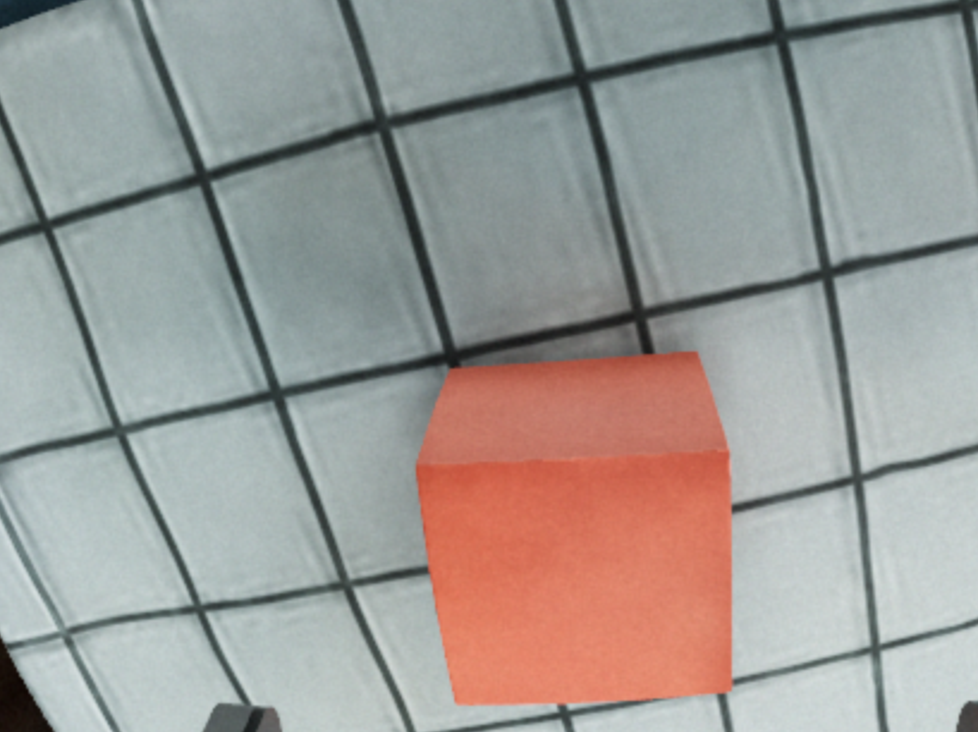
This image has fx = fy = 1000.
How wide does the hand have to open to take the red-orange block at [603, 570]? about 5.0 cm
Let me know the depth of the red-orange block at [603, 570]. about 16.1 cm
